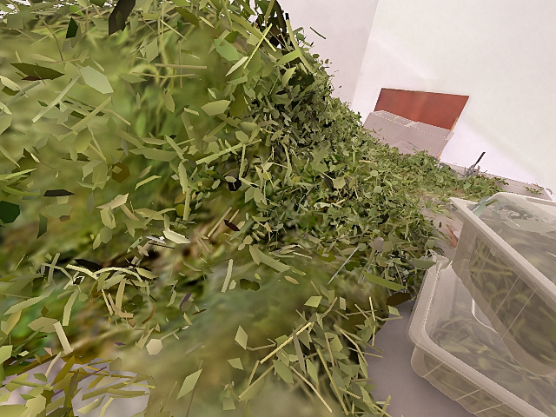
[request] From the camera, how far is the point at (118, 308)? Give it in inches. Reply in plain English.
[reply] In this image, the depth of the point at (118, 308) is roughly 5.4 inches.
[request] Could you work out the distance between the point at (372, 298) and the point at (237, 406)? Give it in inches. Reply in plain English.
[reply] The distance of the point at (372, 298) from the point at (237, 406) is about 5.3 inches.
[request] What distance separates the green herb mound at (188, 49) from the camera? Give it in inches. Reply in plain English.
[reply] The image puts the green herb mound at (188, 49) at a depth of 6.2 inches.
